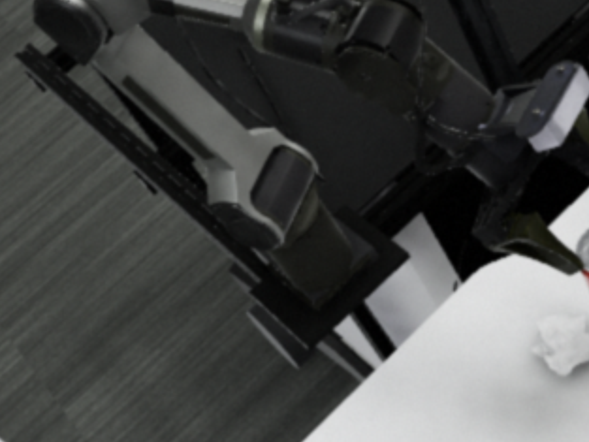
(1) Please report how much more distance separates the camera from the crumpled white tissue at x=559, y=341 than from point x=298, y=15.
Solution: 0.24 m
(2) Could you figure out which of point x=164, y=213 and point x=381, y=46 is farther away?
Solution: Point x=164, y=213
(3) dist the crumpled white tissue at x=559, y=341 to point x=298, y=15?
Solution: 0.42 m
